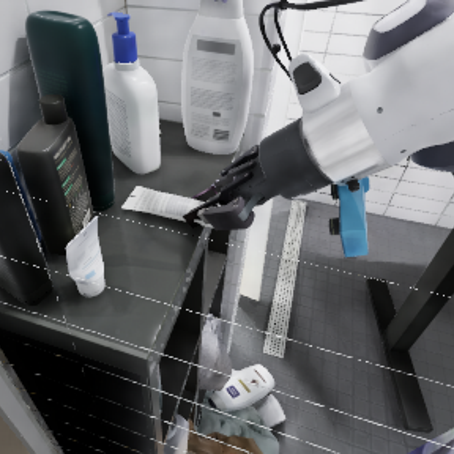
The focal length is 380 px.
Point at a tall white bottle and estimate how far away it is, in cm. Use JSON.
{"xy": [215, 41], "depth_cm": 50.5}
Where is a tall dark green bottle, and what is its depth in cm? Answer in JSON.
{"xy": [51, 54], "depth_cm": 37.6}
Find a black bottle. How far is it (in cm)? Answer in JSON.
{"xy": [8, 229], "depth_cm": 32.9}
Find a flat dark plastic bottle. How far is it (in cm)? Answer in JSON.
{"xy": [41, 167], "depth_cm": 36.2}
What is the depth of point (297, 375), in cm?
130.1
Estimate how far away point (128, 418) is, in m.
0.478
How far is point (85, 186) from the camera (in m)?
0.453
